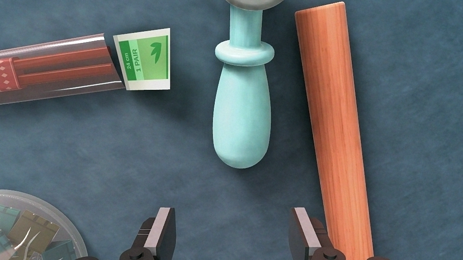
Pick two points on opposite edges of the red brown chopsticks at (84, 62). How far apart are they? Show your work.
True span ≈ 3.0 cm
Edges: (82, 36), (87, 92)
Span in pixels = √((87 − 82)² + (92 − 36)²) = 56 px
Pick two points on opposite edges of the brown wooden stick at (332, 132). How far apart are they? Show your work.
True span ≈ 2.5 cm
Edges: (312, 135), (359, 130)
Span in pixels = √((359 − 312)² + (135 − 130)²) = 47 px
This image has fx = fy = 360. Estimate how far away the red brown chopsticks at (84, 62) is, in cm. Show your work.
Depth = focal length × true span ÷ span in pixels = 360 × 3.0 ÷ 56 = 19.3 cm
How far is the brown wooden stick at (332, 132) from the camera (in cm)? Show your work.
Depth = focal length × true span ÷ span in pixels = 360 × 2.5 ÷ 47 = 19.1 cm
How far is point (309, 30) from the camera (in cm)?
17.9
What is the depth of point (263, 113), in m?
0.181
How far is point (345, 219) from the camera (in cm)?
20.5
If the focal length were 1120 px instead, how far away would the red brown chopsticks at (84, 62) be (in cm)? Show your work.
Depth = focal length × true span ÷ span in pixels = 1120 × 3.0 ÷ 56 = 60.0 cm
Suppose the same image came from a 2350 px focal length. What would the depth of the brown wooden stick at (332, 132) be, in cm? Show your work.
Depth = focal length × true span ÷ span in pixels = 2350 × 2.5 ÷ 47 = 125.0 cm
